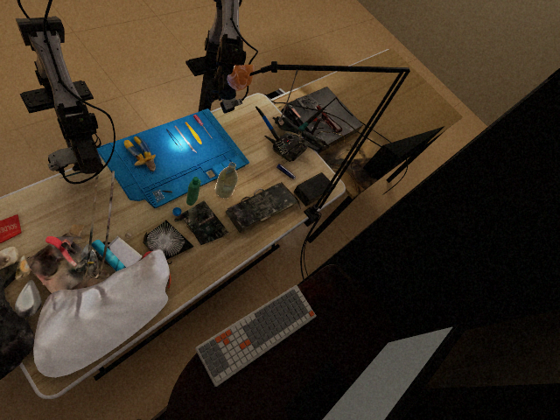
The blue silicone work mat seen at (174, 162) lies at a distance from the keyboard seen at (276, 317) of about 0.65 m.
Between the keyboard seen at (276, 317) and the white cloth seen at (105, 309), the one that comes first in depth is the white cloth.
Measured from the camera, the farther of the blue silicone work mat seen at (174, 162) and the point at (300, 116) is the point at (300, 116).
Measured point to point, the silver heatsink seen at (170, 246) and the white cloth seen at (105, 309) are 0.26 m apart.
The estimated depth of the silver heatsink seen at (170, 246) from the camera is 1.11 m.
